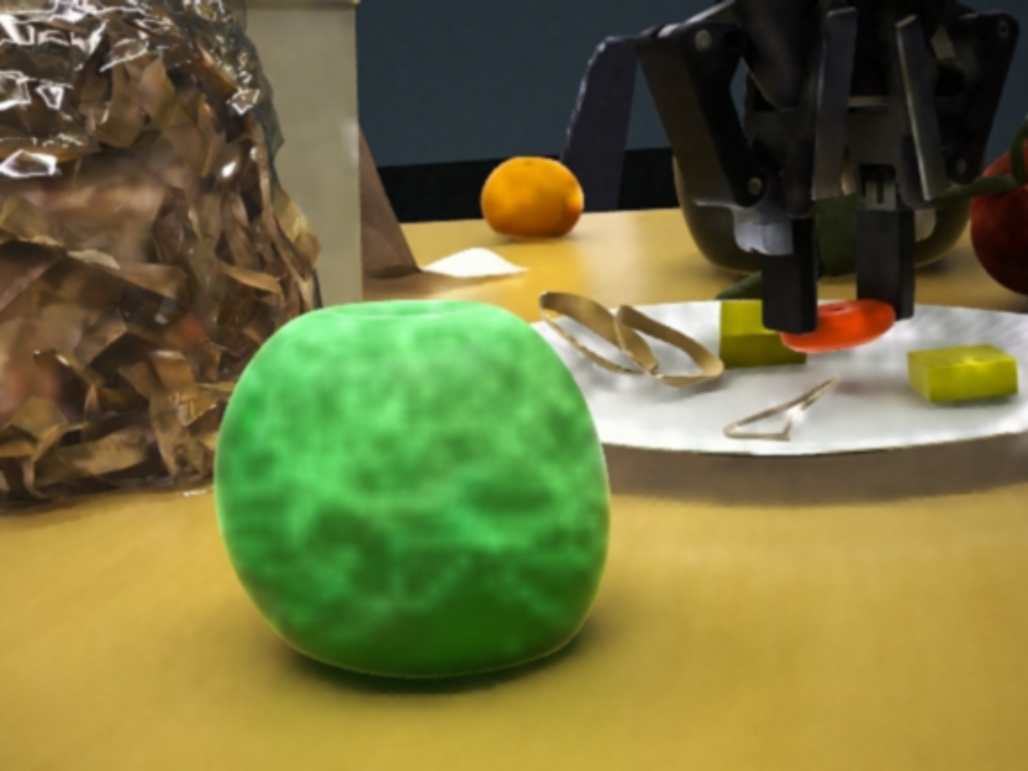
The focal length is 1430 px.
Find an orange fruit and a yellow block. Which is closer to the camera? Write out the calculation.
Orange fruit: pixel (522, 181), depth ≈ 102.4 cm
Yellow block: pixel (982, 370), depth ≈ 44.6 cm
Depths: 44.6 < 102.4
Answer: yellow block
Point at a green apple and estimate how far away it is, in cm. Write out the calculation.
Position in the image: (398, 457)
Edge pixels: (214, 489), (610, 489)
Size in pixels = 610 - 214 = 396 px
Real size ≈ 7.6 cm
Distance = focal length * real size / size in pixels = 1430 * 7.6 / 396 = 27.4 cm
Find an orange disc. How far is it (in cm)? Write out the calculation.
Position in the image: (843, 322)
Edge pixels: (781, 337), (895, 314)
Size in pixels = sqrt((895 - 781)^2 + (337 - 314)^2) = 116 px
Real size ≈ 3.8 cm
Distance = focal length * real size / size in pixels = 1430 * 3.8 / 116 = 46.8 cm
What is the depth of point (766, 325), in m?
0.480
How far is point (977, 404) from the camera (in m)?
0.450
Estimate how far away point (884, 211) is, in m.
0.480
